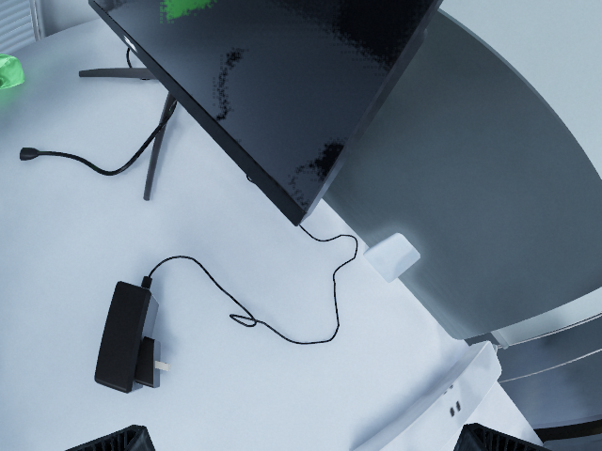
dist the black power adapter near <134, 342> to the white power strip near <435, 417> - 30cm
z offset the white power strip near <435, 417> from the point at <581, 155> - 10cm
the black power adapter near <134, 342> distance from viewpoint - 16cm
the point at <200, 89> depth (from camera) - 19cm
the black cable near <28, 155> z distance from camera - 22cm
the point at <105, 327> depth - 16cm
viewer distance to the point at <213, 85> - 17cm
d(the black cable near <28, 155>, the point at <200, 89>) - 28cm
